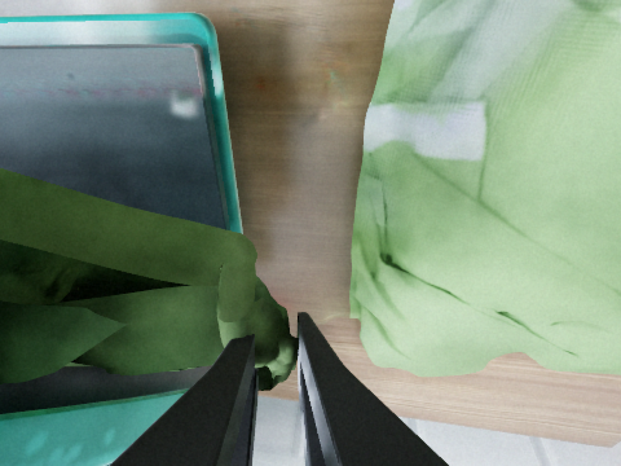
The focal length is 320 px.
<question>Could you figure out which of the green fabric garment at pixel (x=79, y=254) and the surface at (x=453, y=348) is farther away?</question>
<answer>The surface at (x=453, y=348).</answer>
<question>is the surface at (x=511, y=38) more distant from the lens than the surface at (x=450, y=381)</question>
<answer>Nope.</answer>
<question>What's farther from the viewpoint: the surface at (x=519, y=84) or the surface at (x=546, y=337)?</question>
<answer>The surface at (x=546, y=337).</answer>
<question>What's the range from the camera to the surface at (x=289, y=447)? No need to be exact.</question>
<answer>Around 43 centimeters.</answer>
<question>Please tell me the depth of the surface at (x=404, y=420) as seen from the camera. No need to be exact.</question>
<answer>Around 46 centimeters.</answer>
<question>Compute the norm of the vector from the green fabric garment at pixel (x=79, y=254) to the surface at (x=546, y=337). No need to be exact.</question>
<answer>Around 25 centimeters.</answer>
